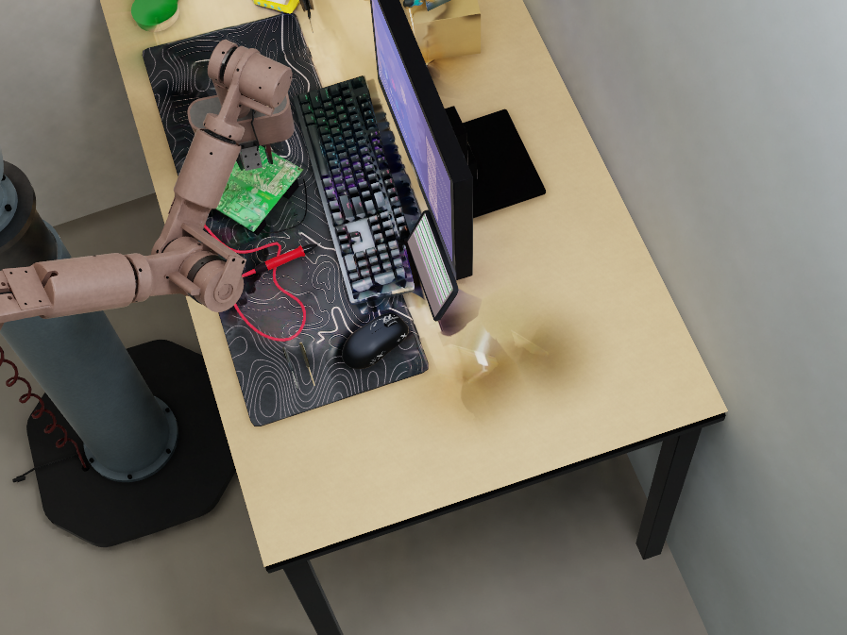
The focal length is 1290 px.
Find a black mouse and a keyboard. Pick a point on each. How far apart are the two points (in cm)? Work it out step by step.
Black mouse: pixel (373, 346), depth ≈ 205.0 cm
Keyboard: pixel (330, 140), depth ≈ 225.4 cm
Difference across the image ≈ 37.2 cm
Depth difference = 225.4 - 205.0 = 20.4 cm
Distance = sqrt(difference across the image^2 + depth difference^2) = sqrt(37.2^2 + 20.4^2) = 42.4 cm
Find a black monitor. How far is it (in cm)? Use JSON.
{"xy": [453, 192], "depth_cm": 187.0}
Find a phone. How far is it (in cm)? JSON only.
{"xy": [428, 247], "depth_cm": 208.4}
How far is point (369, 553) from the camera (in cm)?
271.4
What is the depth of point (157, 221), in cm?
315.0
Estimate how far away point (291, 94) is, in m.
2.337
